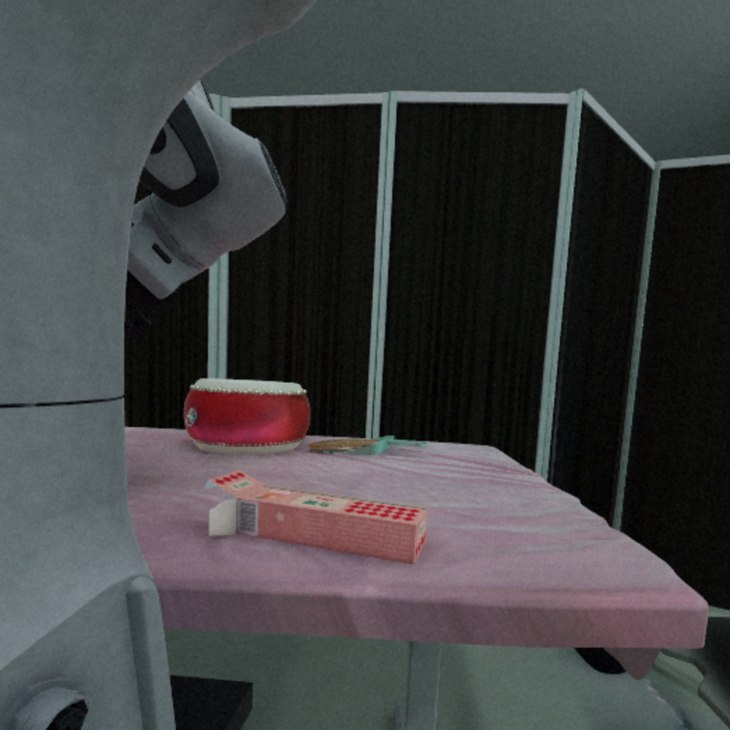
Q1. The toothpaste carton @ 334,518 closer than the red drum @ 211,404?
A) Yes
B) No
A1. A)

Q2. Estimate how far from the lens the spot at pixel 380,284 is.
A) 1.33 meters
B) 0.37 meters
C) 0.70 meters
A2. A)

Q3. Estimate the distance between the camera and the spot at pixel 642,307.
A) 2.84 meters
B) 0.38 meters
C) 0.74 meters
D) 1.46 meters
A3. D)

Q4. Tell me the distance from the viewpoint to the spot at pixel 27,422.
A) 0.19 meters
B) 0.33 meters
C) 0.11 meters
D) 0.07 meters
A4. C)

